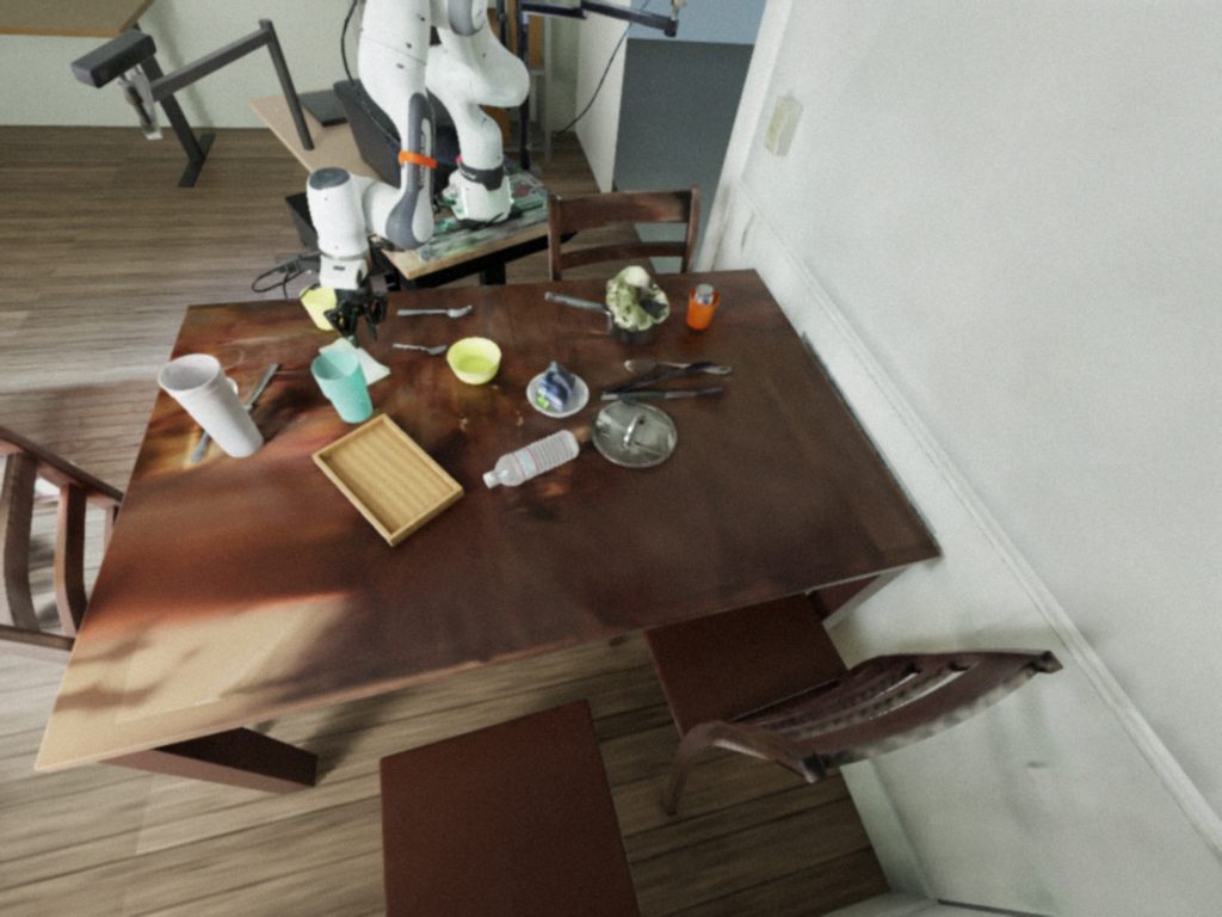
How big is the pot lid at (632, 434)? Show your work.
Actual size ~ 19.2 cm
Endpoints: (591, 434), (676, 434)
Apparent size = 676 - 591 = 85 px
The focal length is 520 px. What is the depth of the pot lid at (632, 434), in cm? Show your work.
Depth = focal length * actual size / apparent size = 520 * 19.2 / 85 = 117.5 cm
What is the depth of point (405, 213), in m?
0.96
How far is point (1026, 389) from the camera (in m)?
0.85
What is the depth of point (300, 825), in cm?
128.1
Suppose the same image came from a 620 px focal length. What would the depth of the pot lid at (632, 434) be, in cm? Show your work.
Depth = focal length * actual size / apparent size = 620 * 19.2 / 85 = 140.0 cm
